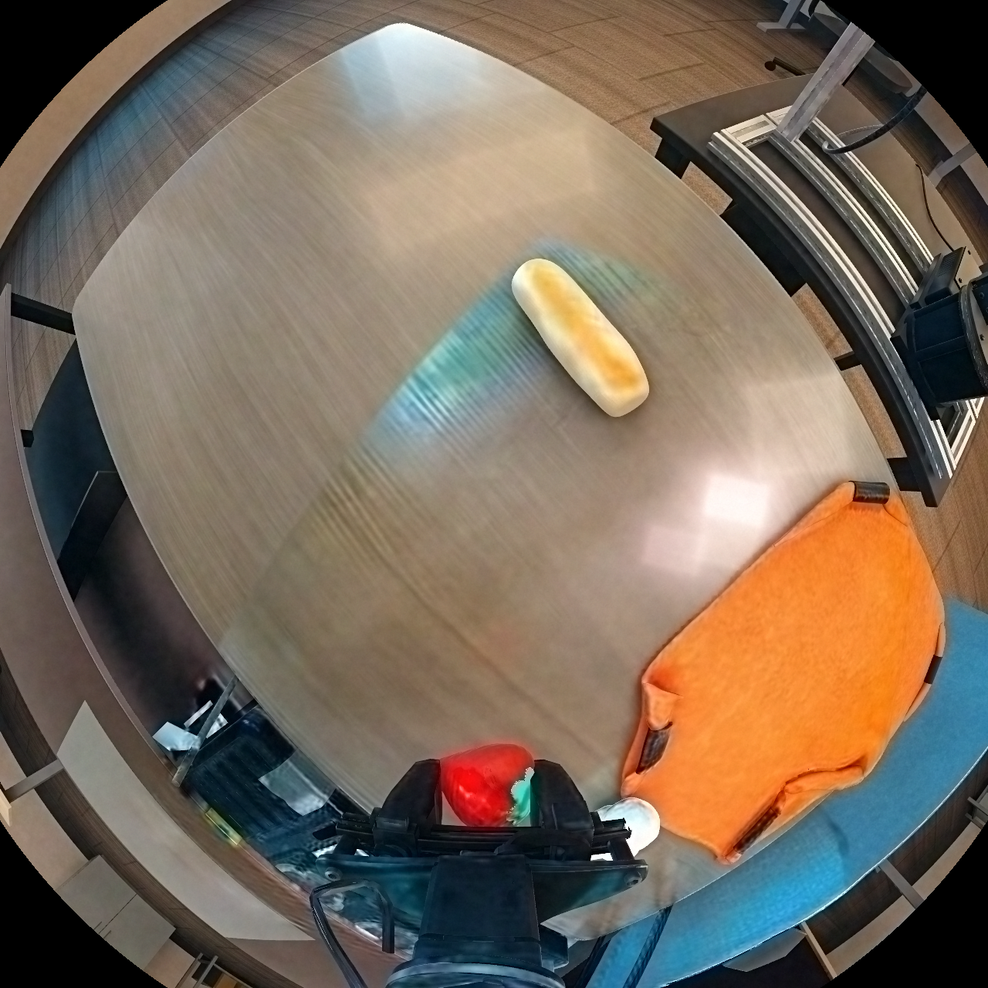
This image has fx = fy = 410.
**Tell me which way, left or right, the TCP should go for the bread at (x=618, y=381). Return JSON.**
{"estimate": "right"}

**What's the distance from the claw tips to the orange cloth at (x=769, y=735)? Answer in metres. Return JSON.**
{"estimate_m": 0.205}

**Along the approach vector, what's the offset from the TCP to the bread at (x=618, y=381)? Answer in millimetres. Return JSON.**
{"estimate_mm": 11}

